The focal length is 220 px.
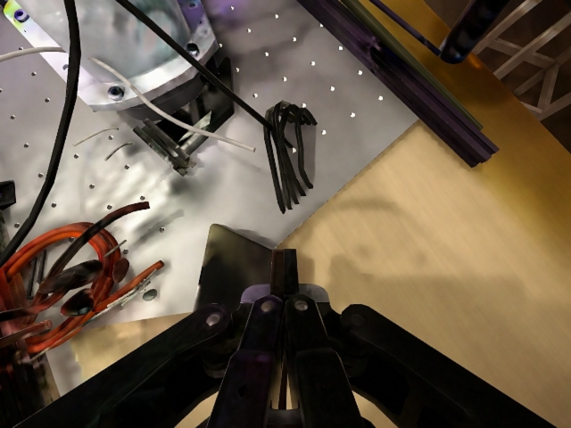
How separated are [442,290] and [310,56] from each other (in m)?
0.300

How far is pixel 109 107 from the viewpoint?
8.14 inches

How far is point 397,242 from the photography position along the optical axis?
23.8 centimetres

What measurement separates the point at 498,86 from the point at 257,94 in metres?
0.297

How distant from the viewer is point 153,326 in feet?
0.722

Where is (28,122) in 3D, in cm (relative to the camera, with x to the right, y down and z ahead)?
(-28.4, -10.1, 24.5)

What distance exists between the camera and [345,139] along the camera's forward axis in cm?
24.6

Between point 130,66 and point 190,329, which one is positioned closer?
point 190,329

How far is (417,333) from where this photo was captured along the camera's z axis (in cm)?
22.2

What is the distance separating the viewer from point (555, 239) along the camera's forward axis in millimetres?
241

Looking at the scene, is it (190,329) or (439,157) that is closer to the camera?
(190,329)

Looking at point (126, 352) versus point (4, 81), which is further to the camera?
point (4, 81)

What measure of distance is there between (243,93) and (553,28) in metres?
1.044

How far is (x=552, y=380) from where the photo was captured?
216mm

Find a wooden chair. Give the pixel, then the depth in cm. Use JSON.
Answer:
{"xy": [544, 62], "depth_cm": 96.9}

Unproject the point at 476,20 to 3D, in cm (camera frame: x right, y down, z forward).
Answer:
(19.9, -20.2, 23.1)

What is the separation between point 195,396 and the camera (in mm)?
74

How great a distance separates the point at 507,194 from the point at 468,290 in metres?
0.118
